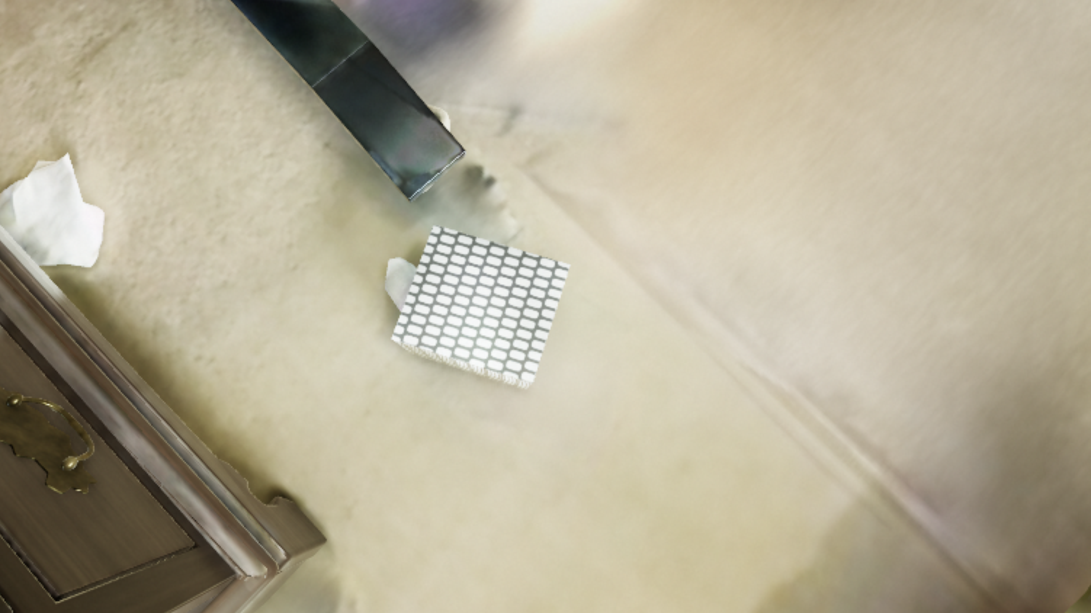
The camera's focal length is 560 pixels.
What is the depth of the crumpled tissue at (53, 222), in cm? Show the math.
Actual span ≈ 11.2 cm
Edges: (26, 177), (80, 265)
Apparent span = √((80 - 26)² + (265 - 177)²) = 103 px
Distance = focal length × actual span / apparent span = 560 × 11.2 / 103 = 60.9 cm
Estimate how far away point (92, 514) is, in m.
0.36
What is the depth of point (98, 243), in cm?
62.8
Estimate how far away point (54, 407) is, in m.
0.41
